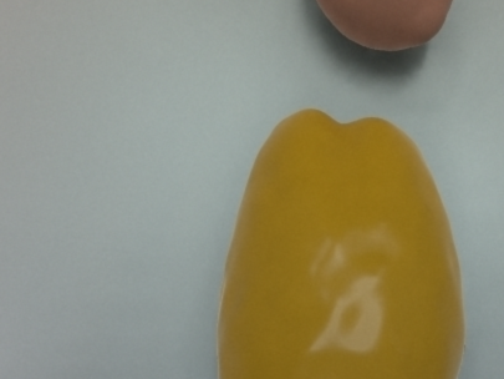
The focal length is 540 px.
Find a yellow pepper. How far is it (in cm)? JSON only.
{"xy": [339, 303], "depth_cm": 13.3}
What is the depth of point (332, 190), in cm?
14.6
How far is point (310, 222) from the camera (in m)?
0.141
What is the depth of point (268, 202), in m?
0.149
